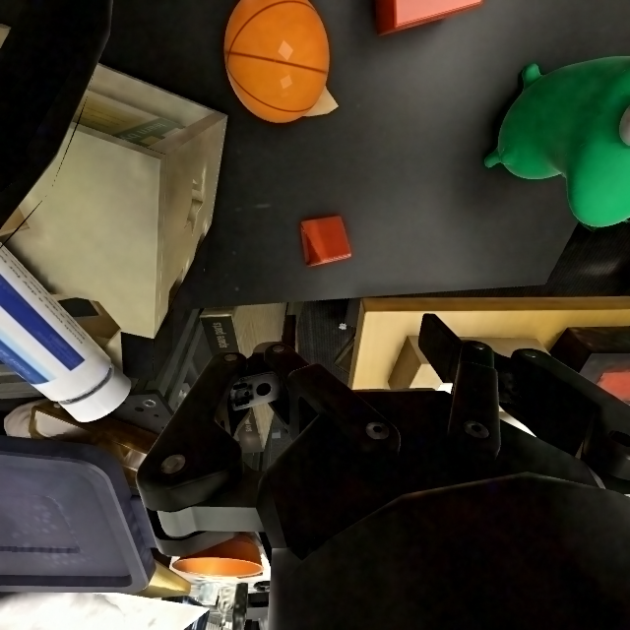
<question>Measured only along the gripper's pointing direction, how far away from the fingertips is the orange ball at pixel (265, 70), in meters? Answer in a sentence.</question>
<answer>Along the tool axis, the orange ball at pixel (265, 70) sits beyond the tool tip by 0.041 meters.</answer>
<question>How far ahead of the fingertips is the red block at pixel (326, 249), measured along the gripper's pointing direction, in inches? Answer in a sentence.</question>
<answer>Along the tool axis, the red block at pixel (326, 249) sits beyond the tool tip by 4.1 inches.</answer>
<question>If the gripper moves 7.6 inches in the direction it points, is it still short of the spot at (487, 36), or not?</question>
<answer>no</answer>
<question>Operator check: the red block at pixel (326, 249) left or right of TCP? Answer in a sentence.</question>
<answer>The red block at pixel (326, 249) is positioned to the gripper's left.</answer>
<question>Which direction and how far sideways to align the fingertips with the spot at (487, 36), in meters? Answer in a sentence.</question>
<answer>Measured left/right from the fingertips, the spot at (487, 36) sits 0.096 meters right.</answer>
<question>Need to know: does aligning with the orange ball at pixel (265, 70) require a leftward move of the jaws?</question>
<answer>yes</answer>
